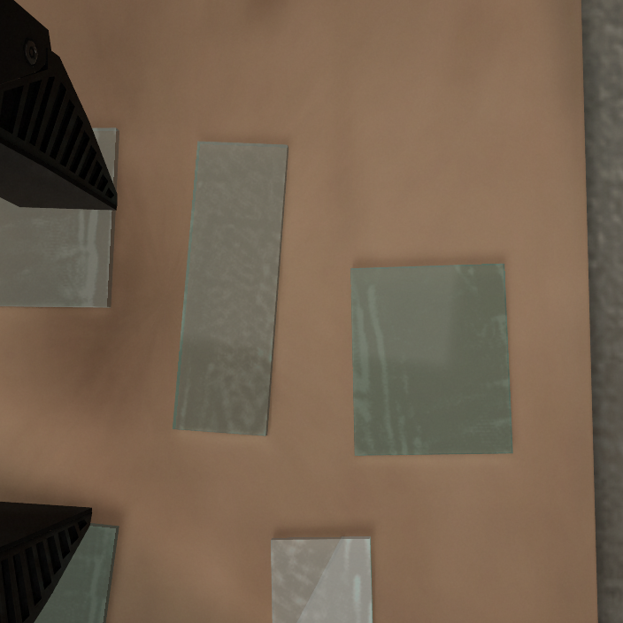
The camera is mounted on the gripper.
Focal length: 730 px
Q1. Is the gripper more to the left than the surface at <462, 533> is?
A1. yes

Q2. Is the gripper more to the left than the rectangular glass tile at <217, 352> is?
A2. yes

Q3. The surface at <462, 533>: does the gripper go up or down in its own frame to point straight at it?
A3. down

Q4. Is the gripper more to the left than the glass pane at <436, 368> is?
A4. yes

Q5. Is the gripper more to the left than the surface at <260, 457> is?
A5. yes

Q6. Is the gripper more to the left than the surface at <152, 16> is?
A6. yes

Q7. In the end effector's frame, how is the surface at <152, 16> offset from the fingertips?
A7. 1.4 cm to the right, 10.6 cm up, 1.5 cm forward

